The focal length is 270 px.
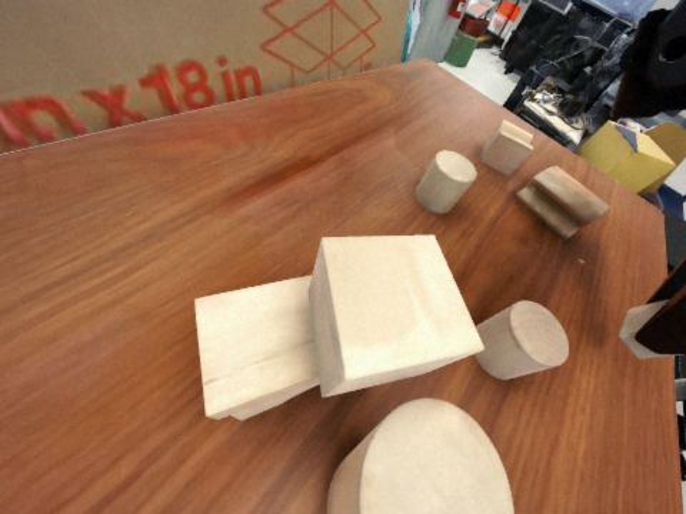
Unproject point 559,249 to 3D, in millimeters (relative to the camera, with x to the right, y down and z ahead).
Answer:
(167, -6, 188)

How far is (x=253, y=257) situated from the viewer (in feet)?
0.441

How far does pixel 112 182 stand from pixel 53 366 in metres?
0.087

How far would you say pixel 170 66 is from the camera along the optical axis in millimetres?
183

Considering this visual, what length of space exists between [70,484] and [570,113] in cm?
151.9

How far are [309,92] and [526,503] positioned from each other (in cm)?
28.9

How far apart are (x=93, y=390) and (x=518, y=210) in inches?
10.32

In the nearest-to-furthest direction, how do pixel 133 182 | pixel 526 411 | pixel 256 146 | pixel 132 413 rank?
pixel 132 413
pixel 526 411
pixel 133 182
pixel 256 146

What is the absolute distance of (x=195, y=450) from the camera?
0.302ft

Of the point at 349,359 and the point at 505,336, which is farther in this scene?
the point at 505,336

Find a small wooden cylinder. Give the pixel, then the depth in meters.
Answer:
[518, 337], 0.103 meters

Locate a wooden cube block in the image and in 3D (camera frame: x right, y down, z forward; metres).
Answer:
[406, 326], at (0.013, 0.013, 0.051)

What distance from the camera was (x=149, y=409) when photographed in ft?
0.316

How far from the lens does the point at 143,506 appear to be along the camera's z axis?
0.084 metres

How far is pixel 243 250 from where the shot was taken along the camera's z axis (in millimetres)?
136

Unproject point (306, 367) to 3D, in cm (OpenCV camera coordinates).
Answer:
(-0.8, 2.9, 7.1)

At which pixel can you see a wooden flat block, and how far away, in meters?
(249, 333), 0.073 meters

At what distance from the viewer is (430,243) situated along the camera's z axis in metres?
0.064

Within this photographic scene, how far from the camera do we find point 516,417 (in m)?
0.115

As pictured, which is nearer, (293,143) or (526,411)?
(526,411)
